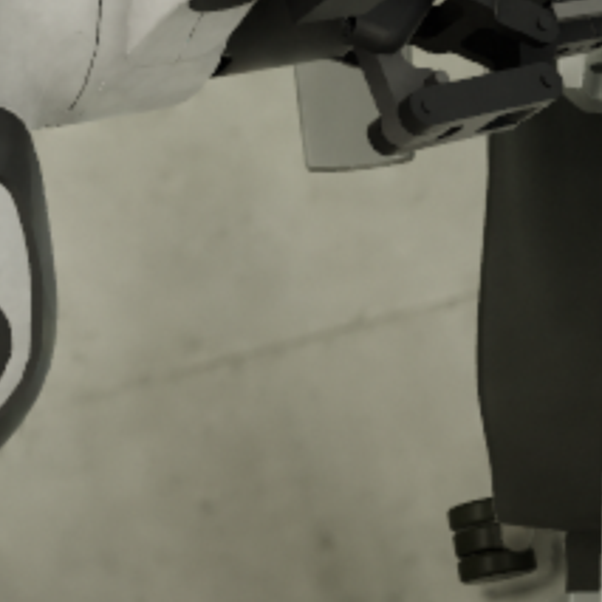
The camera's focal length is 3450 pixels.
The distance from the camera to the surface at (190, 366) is 7.3 feet.
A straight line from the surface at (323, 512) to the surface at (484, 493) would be 0.3 feet long.
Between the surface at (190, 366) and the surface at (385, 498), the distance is 0.5 feet.
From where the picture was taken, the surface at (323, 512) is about 7.2 feet away.
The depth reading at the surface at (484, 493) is 7.2 feet.
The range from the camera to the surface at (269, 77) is 7.4 feet.
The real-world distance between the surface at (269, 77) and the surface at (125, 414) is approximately 0.8 feet.
